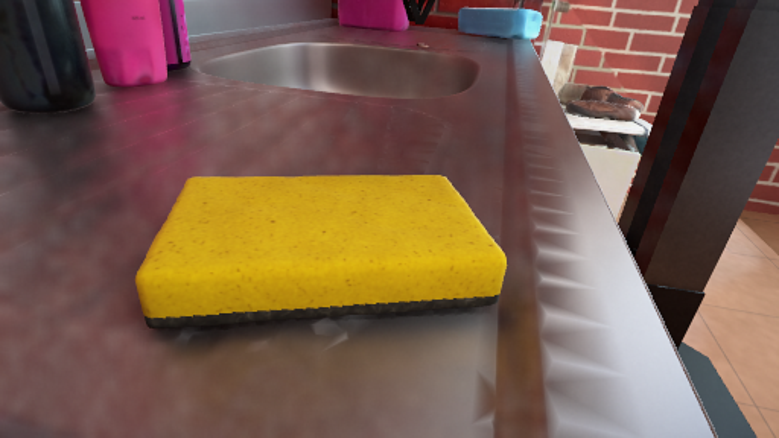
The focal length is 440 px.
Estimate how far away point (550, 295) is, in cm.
14.8
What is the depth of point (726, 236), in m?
0.54
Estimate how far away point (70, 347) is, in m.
0.12
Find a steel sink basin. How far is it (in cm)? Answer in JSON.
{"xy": [340, 64], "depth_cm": 80.9}
